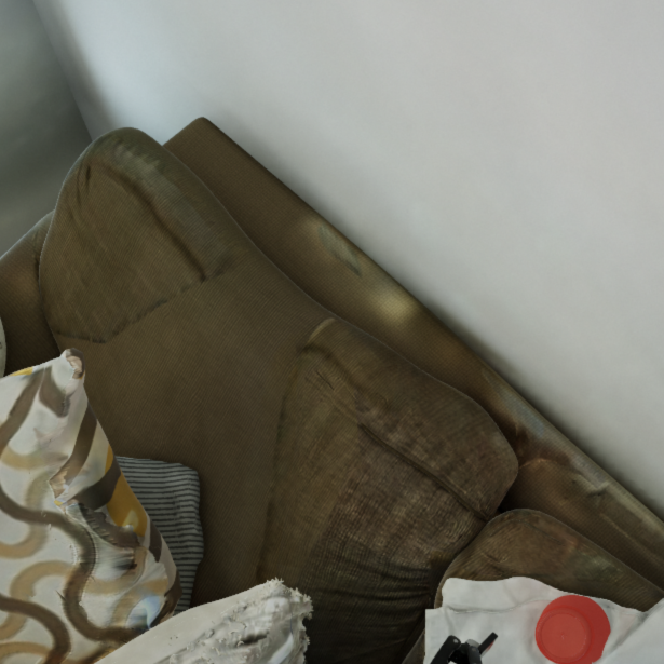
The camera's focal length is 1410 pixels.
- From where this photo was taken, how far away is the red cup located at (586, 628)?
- 1.39 meters
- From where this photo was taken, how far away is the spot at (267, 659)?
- 1.50 meters
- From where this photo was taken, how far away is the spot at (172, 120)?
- 2.00 meters
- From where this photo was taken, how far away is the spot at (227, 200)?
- 1.81 meters
